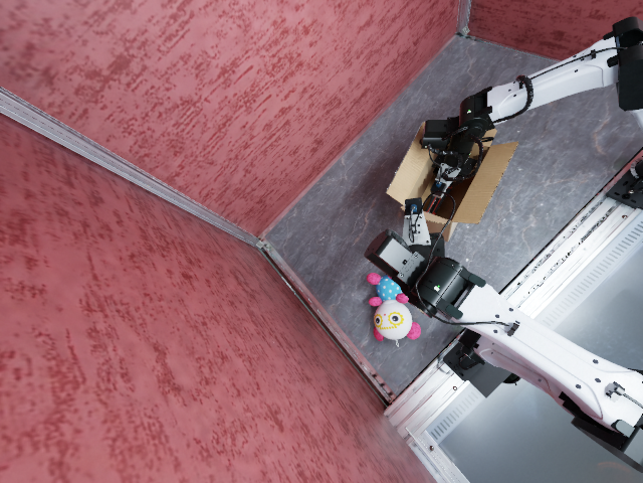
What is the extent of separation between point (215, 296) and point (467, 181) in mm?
796

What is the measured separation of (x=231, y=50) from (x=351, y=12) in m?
0.365

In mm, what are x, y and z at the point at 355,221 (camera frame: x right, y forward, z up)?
(120, 915, 70)

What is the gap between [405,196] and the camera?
701 mm

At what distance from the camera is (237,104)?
0.673 m

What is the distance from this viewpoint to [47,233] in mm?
311

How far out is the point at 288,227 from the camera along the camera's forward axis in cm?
100.9

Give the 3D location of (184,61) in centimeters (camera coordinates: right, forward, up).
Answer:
(-29.2, 54.8, 38.2)

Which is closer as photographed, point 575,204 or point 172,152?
point 172,152

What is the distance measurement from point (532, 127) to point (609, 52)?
0.438 metres

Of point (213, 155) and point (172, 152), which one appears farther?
point (213, 155)

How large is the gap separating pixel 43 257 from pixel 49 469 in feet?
0.713

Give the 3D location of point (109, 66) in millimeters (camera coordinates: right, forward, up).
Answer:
(-400, 484, 328)

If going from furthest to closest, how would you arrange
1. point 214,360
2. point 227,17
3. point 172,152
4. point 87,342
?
point 172,152 > point 227,17 > point 214,360 > point 87,342

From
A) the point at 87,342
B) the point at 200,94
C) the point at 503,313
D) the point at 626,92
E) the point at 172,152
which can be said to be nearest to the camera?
the point at 87,342

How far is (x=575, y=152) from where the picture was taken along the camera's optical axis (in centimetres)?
73.9

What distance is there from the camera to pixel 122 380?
0.800 feet

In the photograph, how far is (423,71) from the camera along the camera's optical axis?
102.0cm

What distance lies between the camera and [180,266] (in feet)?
1.602

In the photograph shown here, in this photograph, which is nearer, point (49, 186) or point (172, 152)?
point (49, 186)

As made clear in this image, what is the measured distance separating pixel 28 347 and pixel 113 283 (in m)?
0.130

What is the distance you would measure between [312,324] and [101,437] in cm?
67.2

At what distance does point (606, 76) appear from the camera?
1.405 feet
